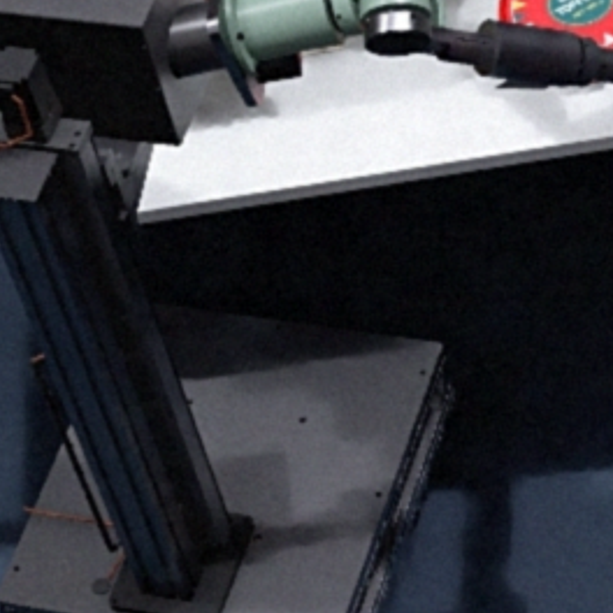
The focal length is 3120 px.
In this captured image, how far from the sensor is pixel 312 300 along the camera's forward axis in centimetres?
535.1

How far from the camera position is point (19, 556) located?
15.261ft

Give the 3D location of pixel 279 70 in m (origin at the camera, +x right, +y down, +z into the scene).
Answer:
(-0.034, -0.298, 3.929)

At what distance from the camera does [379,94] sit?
4.556m

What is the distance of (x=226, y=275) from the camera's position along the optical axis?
5.425 metres

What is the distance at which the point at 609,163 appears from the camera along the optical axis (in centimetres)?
541.7

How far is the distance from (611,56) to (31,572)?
125.7cm

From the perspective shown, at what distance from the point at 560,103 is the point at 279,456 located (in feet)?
2.254

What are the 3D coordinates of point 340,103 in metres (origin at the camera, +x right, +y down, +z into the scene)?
(0.049, -0.298, 4.559)

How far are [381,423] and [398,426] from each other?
0.026 metres

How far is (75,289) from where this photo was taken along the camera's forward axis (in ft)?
13.090

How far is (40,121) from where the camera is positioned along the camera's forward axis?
12.659 ft

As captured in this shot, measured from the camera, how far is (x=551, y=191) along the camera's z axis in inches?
212.68

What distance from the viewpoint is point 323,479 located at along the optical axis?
463.4 cm

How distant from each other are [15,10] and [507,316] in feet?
5.143

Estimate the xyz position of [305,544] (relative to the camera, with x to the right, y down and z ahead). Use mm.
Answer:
(-2, 348, 4566)
